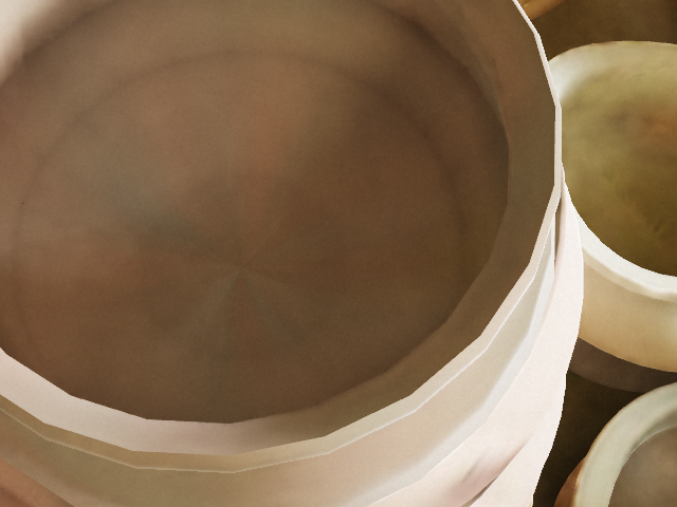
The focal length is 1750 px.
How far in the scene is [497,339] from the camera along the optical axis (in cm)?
39.7

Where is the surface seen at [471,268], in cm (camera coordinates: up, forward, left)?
(-0.4, 44.0, -3.3)

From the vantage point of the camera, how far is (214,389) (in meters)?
0.441

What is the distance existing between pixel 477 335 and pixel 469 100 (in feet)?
0.313

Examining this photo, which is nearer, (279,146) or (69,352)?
(69,352)

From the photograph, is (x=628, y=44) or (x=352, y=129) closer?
(x=352, y=129)

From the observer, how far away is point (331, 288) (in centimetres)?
45.6

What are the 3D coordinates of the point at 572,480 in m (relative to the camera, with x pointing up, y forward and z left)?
(-0.091, 0.698, -0.094)

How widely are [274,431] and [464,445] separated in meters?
0.093

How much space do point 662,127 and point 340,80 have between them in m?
0.314

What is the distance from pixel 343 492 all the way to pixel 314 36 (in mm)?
134

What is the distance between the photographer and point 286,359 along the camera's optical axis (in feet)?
1.464

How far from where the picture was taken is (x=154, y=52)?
470mm

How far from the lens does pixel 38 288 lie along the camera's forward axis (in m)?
0.447

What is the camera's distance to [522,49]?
0.405m

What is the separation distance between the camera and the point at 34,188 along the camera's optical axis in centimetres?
45.8

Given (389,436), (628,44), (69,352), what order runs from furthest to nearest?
(628,44), (69,352), (389,436)

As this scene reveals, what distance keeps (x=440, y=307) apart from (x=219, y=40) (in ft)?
0.318

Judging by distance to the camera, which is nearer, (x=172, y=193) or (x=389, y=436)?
(x=389, y=436)

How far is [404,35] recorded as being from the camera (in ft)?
1.502

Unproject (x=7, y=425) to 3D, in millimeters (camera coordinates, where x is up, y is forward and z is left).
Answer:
(-39, 395, 75)

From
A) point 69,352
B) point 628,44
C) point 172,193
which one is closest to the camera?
point 69,352

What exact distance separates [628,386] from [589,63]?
0.451ft
